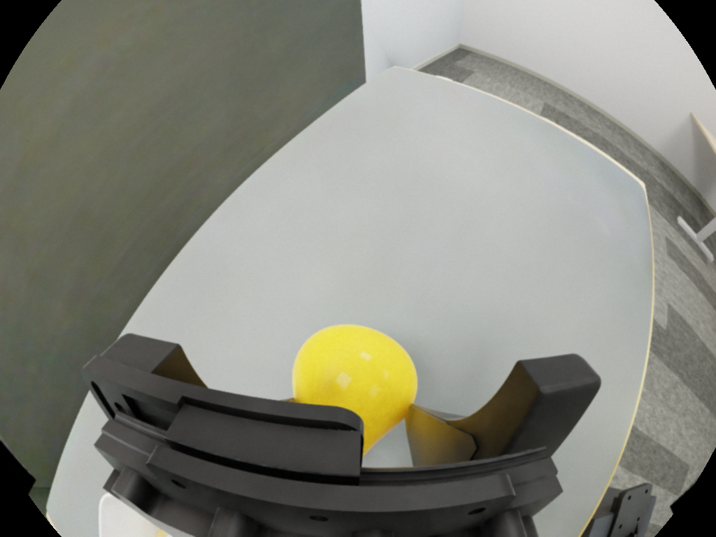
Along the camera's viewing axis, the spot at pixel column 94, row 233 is 31.3 centimetres out.
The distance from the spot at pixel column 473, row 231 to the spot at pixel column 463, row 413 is 19.4 centimetres.
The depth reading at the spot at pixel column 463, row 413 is 21.1 centimetres.
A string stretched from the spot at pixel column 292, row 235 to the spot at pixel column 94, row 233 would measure 37.3 centimetres.
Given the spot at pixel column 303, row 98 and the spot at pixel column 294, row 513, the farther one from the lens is the spot at pixel column 303, row 98.
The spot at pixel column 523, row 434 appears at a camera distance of 4.3 centimetres.
